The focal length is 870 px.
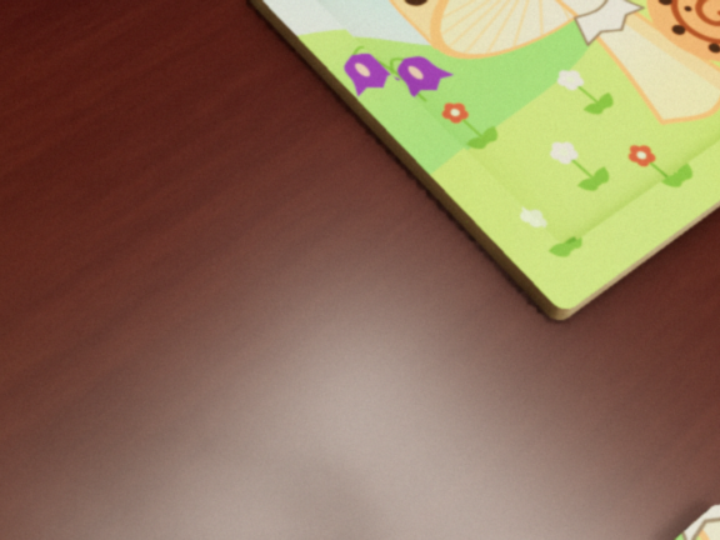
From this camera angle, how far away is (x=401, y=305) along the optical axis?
0.178 meters

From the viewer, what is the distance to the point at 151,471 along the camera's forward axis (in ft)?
0.519

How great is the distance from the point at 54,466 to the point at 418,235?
8.6 cm

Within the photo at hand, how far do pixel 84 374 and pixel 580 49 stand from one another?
0.136 metres

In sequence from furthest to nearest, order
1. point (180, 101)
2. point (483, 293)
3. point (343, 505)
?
point (180, 101), point (483, 293), point (343, 505)

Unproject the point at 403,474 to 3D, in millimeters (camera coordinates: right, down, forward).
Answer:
(8, 38, 161)

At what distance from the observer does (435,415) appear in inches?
6.56

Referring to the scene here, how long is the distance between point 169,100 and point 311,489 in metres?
0.096

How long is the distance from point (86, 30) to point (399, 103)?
7.9 cm

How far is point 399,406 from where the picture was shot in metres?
0.167

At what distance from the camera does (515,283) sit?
18.2 cm

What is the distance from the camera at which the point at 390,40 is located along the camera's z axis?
0.209 metres

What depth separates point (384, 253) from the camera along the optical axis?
184mm

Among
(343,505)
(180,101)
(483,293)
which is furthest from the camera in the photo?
(180,101)

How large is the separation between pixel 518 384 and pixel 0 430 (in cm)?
9.9

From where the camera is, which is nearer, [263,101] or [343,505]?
[343,505]

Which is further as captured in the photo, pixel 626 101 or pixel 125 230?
pixel 626 101

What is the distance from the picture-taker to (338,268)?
18.1 centimetres

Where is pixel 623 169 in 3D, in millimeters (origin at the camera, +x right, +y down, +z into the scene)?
(58, -22, 194)

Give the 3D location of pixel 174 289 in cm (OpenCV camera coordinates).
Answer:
(-3.8, 0.4, 17.7)

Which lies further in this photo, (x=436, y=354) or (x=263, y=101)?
(x=263, y=101)

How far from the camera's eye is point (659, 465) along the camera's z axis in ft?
0.539

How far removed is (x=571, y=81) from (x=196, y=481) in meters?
0.124
